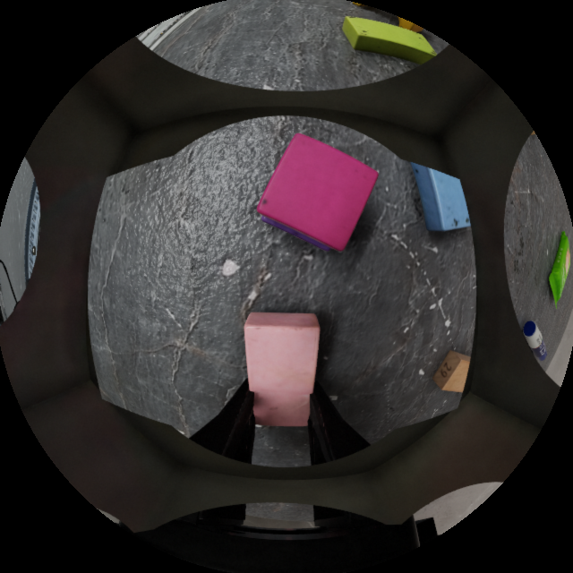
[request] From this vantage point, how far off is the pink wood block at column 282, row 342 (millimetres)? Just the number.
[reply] 75
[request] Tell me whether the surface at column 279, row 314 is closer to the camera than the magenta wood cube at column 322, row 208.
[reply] No.
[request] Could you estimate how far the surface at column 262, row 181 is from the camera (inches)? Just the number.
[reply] 3.3
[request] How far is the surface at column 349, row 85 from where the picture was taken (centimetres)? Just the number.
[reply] 6.6
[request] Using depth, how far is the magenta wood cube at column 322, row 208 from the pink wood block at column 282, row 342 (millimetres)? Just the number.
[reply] 50
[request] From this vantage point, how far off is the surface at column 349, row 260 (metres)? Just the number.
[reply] 0.090
